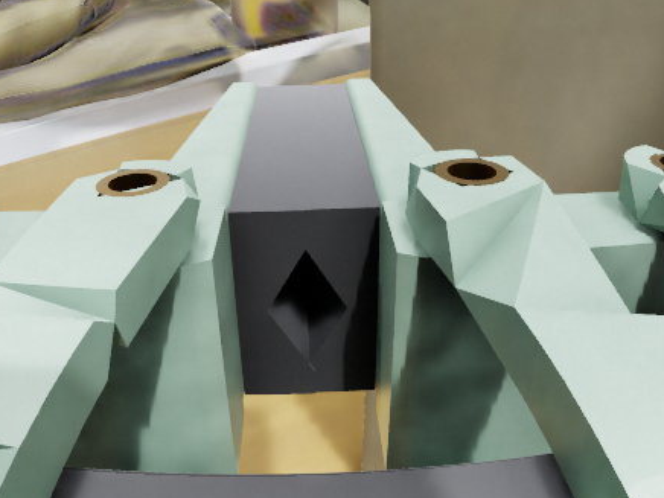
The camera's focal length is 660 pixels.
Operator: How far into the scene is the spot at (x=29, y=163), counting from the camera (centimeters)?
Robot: That's 38.5cm.
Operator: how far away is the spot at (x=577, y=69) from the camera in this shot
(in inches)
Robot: Somewhere near 4.1in.
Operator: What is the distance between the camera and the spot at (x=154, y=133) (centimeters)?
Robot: The camera is 40.8cm from the spot at (x=154, y=133).
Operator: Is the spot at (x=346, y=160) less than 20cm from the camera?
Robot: yes
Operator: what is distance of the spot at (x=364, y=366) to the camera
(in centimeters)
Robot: Looks like 6.8cm.
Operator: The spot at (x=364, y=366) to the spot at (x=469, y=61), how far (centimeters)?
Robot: Looks like 6.7cm.
